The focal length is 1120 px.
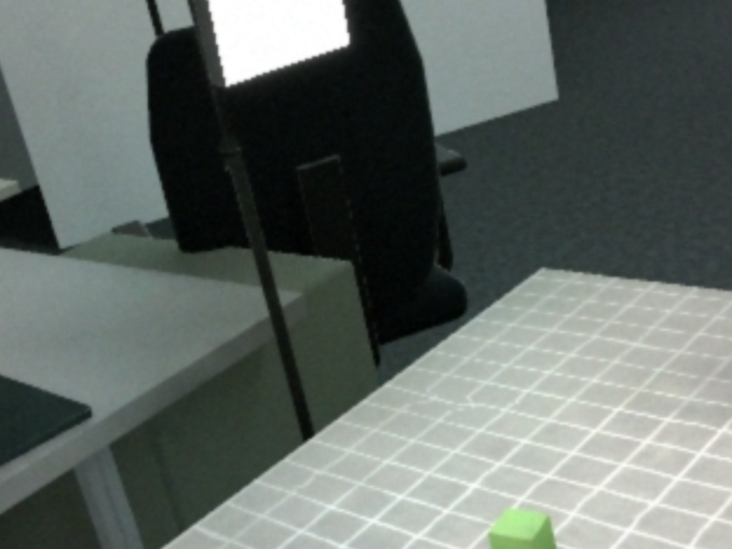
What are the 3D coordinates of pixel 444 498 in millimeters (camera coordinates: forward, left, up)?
(940, -65, -187)

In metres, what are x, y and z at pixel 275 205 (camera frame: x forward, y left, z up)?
(1.817, 0.147, 0.112)

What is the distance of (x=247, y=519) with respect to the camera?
96.6 cm

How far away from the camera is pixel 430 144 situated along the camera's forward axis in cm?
193.3

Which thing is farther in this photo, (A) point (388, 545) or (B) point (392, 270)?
(B) point (392, 270)

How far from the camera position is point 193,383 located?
1.360m

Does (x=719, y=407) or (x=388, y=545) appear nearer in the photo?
(x=388, y=545)

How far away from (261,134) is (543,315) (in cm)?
69.3

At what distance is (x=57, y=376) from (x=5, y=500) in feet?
0.824

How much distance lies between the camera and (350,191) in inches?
72.94

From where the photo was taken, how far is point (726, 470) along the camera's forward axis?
90.3cm

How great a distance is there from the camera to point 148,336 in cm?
145.9

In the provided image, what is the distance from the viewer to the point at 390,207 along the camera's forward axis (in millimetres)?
1905

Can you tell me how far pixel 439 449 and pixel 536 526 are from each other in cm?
20.0

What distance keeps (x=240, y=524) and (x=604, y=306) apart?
0.480m

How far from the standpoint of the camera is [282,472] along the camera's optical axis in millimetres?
1028

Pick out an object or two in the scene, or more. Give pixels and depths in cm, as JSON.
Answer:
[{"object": "green cube block", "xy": [533, 531], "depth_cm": 81.9}]

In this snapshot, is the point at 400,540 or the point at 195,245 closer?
the point at 400,540
